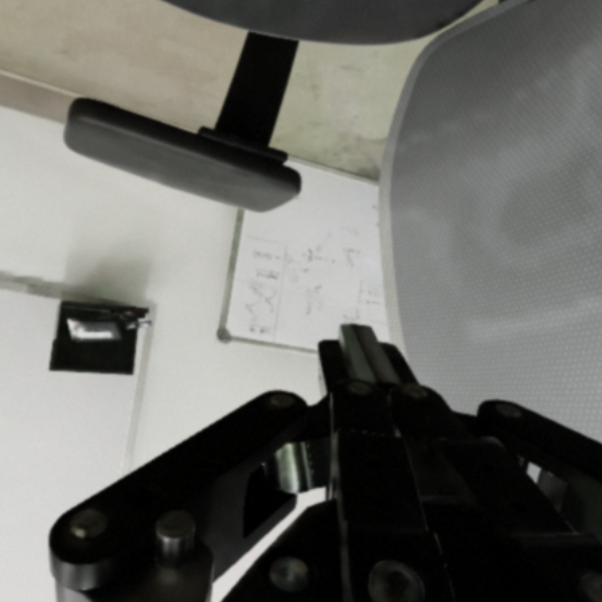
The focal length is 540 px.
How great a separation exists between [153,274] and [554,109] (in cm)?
119.2

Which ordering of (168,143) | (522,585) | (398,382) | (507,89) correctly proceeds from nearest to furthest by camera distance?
1. (522,585)
2. (398,382)
3. (507,89)
4. (168,143)

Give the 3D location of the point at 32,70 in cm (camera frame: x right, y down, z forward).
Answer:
(-68.8, -59.1, 128.0)

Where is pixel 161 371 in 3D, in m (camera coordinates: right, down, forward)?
(-0.365, 0.182, 1.384)

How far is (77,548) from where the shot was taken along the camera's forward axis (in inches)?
3.02

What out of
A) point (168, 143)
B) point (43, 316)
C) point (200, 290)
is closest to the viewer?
point (168, 143)

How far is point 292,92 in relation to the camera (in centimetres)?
130.4

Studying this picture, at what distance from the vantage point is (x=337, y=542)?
85 millimetres

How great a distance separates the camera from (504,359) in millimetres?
378

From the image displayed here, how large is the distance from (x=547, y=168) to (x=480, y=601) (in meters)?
0.336

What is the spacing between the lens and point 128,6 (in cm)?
104.4

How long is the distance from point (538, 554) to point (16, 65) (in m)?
1.539

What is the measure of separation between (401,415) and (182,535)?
0.179ft

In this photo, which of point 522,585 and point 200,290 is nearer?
point 522,585

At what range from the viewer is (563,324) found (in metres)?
0.336

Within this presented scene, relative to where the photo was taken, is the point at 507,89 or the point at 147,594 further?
the point at 507,89

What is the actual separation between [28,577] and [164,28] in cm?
123.5

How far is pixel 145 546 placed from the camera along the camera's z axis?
0.083 meters

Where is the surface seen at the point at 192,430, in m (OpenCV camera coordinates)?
(-0.285, 0.335, 1.402)

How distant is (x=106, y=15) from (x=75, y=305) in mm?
639

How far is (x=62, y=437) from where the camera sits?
1237 mm

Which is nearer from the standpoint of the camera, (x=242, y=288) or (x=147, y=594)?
(x=147, y=594)

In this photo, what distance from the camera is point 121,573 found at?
0.265ft
